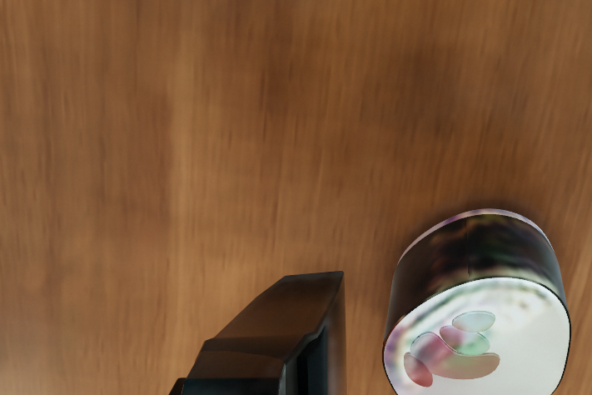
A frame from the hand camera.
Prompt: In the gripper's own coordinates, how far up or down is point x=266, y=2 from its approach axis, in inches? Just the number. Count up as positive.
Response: 2.4

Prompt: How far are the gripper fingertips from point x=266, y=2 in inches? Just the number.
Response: 2.9

